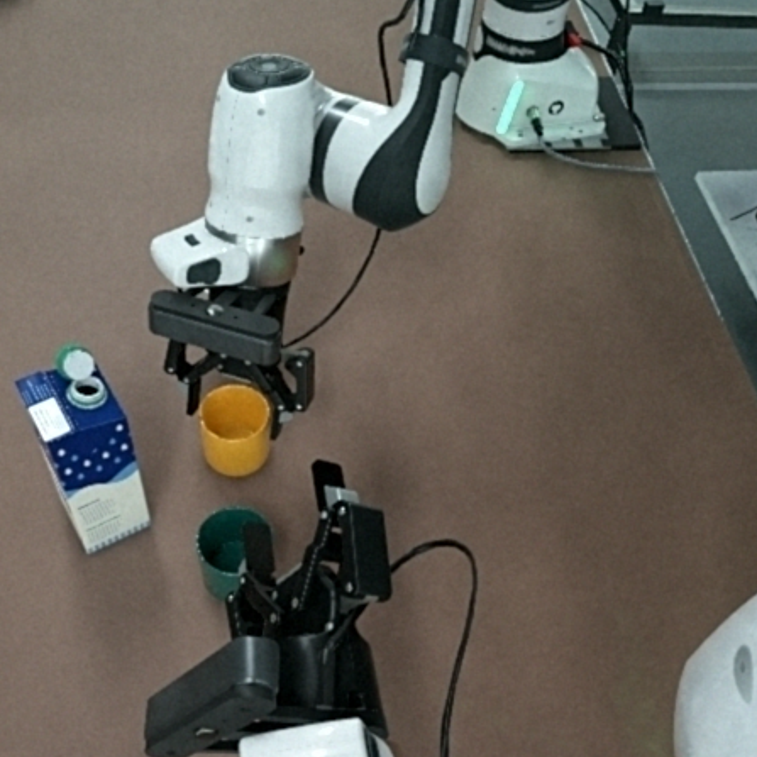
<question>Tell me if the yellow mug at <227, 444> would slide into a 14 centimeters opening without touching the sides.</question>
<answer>yes</answer>
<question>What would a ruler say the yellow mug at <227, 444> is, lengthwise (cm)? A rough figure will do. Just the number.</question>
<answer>10</answer>
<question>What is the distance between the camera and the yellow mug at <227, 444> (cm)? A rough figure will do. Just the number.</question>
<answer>87</answer>
